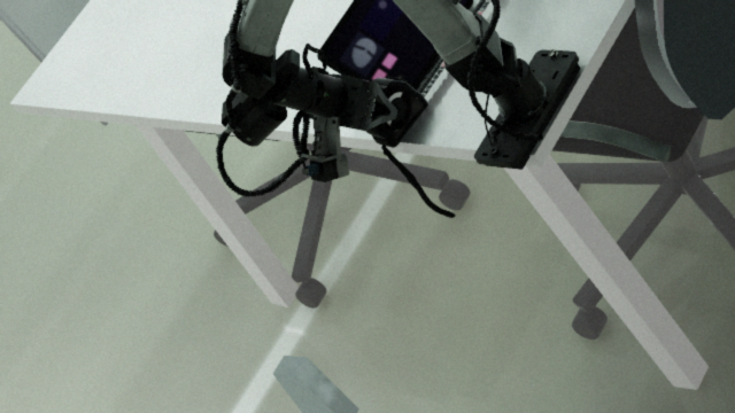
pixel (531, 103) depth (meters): 2.13
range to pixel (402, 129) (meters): 2.27
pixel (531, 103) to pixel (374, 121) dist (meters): 0.22
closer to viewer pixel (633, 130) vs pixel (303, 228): pixel (633, 130)
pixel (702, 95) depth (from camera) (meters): 2.33
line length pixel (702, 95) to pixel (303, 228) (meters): 1.17
